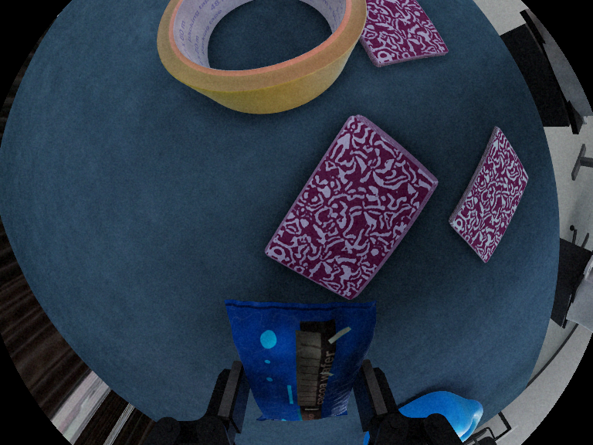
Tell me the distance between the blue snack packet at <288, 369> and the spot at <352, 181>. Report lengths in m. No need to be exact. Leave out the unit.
0.10

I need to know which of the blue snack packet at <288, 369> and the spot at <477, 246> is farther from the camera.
spot at <477, 246>

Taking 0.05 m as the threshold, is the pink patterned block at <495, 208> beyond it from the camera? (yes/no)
yes

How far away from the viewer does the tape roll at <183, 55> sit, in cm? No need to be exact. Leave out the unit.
6

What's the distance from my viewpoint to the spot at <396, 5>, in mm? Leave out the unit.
81

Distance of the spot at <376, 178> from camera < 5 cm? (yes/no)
no

